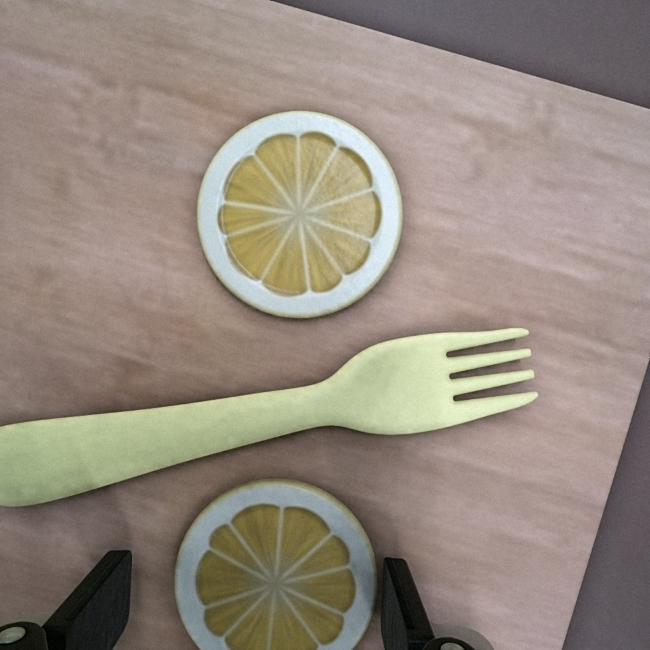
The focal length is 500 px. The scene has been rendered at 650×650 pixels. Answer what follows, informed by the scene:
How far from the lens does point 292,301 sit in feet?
0.455

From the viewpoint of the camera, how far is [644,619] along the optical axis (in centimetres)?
15.9

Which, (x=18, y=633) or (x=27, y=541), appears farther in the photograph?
(x=27, y=541)

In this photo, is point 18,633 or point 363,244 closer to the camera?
point 18,633

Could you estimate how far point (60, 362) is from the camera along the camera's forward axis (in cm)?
14.4

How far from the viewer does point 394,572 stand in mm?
131

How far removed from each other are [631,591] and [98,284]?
7.53 inches

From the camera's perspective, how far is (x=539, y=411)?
0.143 m

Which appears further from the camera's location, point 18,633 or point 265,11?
point 265,11

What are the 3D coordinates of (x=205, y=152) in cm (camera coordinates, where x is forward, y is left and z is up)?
(14.3, 3.4, 5.0)

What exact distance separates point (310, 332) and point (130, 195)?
65 mm

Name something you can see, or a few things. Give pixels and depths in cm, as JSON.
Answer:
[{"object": "pale yellow fork", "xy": [408, 367], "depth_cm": 13.9}]

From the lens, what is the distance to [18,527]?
5.71 inches

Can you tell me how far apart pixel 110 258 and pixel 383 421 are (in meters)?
0.091

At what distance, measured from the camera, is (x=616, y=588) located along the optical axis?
159mm

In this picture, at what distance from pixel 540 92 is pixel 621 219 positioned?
0.140 ft

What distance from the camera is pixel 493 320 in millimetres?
143

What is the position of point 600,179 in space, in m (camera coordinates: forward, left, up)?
(0.142, -0.078, 0.042)
